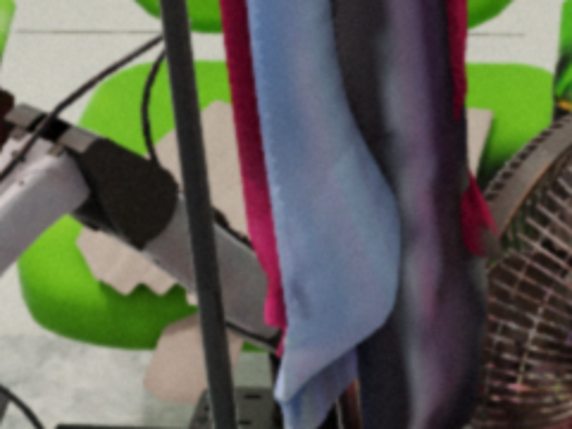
Relative to the camera, pixel 525,137 sits at a depth of 4.6 m.
In camera coordinates, pixel 163,215 has a depth of 3.5 m.
Pixel 163,215 and pixel 456,349 sit about 0.3 m from each other.
